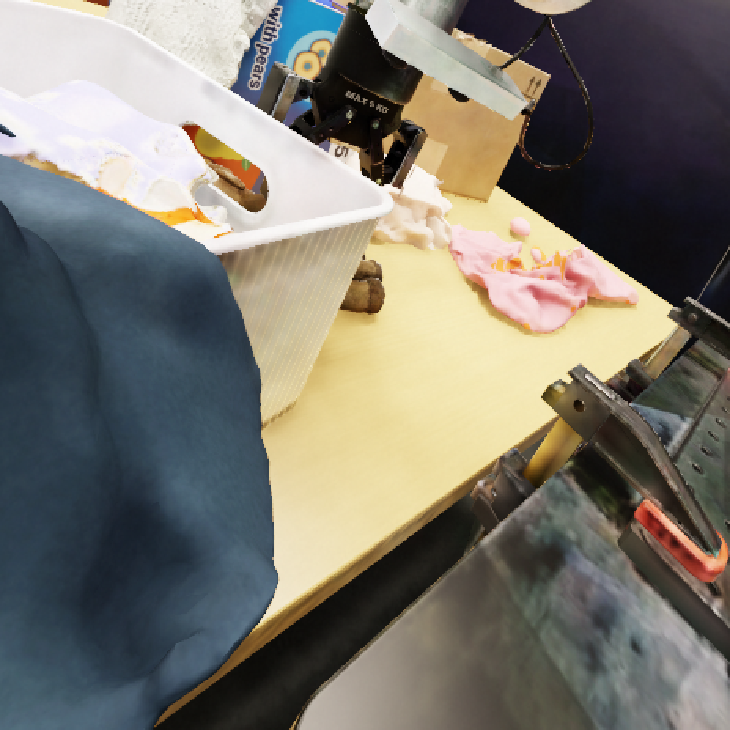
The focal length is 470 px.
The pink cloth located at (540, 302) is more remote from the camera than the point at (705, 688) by 34.4 cm.
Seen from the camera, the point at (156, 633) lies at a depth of 13.1 cm.
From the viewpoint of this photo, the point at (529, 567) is 22.0 cm away.
